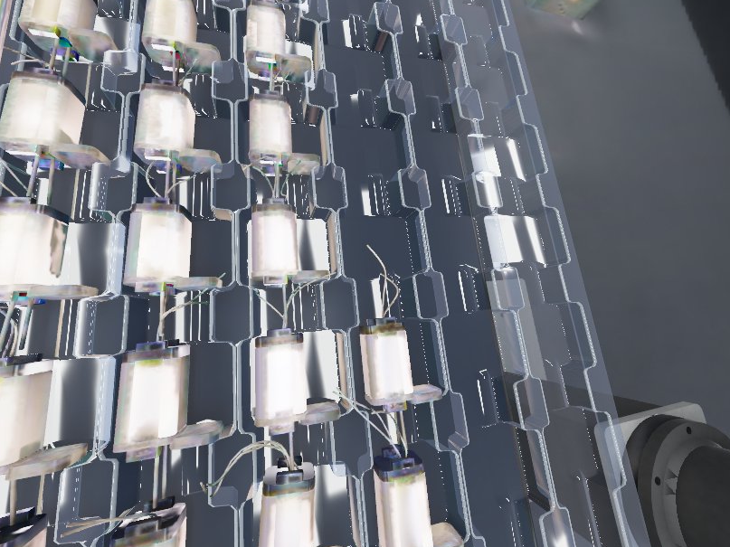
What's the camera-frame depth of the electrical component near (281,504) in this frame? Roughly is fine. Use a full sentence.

From the viewpoint of this photo, the electrical component near (281,504) is 14 cm away.

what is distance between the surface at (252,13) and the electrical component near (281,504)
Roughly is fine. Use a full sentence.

A string stretched from the surface at (252,13) to the electrical component near (281,504) would measure 28 cm.

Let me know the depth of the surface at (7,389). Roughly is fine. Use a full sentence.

In camera coordinates, the surface at (7,389) has a depth of 12 cm.

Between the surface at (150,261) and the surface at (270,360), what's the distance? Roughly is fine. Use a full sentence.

As the crow flies, the surface at (150,261) to the surface at (270,360) is 8 cm.

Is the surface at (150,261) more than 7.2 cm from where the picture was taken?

Yes.

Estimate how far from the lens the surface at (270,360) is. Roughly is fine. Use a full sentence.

From the viewpoint of this photo, the surface at (270,360) is 15 cm away.

